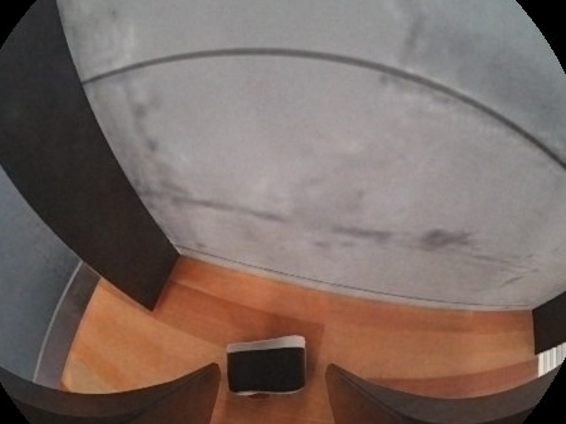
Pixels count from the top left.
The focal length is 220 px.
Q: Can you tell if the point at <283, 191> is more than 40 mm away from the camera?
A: Yes.
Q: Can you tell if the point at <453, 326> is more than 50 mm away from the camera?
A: Yes.
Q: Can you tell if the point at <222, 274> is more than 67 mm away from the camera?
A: Yes.
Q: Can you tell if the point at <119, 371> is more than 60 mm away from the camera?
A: Yes.
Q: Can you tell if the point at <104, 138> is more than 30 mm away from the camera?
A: Yes.
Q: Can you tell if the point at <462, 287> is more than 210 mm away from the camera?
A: No.
